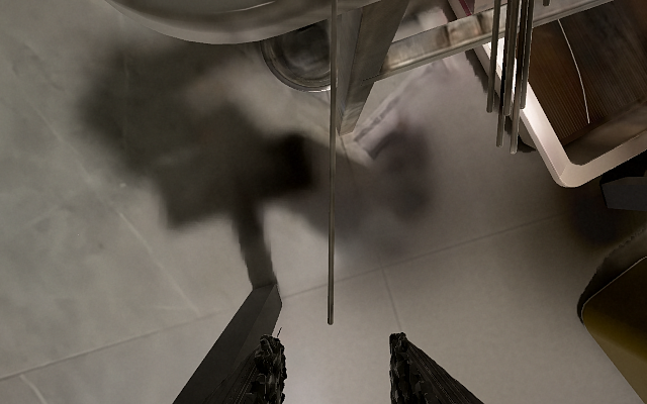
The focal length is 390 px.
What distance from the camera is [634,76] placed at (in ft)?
1.894

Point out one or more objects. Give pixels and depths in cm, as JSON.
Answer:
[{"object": "tray", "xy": [629, 133], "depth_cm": 52.5}, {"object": "skewer", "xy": [333, 191], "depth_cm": 12.7}]

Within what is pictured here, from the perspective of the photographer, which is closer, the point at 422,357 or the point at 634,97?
the point at 422,357

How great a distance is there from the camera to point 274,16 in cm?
13.4

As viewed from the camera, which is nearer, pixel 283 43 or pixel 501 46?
pixel 501 46

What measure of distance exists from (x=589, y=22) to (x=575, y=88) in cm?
9.6

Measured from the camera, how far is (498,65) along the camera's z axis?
51.2 centimetres

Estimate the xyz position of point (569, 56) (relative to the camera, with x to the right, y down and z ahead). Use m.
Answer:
(0.360, -0.213, 0.577)

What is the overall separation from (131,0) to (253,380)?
0.407ft

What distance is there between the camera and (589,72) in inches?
22.74

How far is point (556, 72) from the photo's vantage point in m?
0.578

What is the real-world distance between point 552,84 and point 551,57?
39 millimetres

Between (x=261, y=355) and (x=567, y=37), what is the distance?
0.678 m

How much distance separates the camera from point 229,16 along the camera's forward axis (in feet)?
0.423

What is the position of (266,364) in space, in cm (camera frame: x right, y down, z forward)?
(-1.1, 3.0, 7.4)

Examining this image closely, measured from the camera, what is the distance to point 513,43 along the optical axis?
0.123 m

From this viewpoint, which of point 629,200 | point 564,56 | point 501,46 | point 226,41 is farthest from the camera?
point 629,200

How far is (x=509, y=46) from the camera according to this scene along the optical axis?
124 mm
